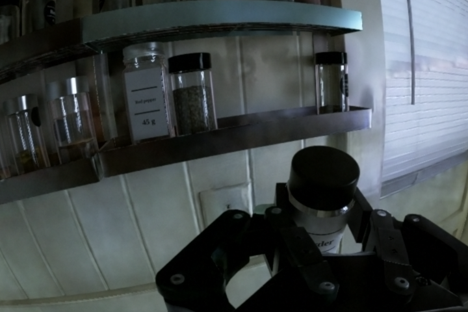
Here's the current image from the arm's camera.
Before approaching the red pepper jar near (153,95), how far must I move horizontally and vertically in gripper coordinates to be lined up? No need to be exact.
left: 0.13m, then up: 0.07m
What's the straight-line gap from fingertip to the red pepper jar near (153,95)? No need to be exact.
0.16m
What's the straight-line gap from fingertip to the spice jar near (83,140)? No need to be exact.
0.21m
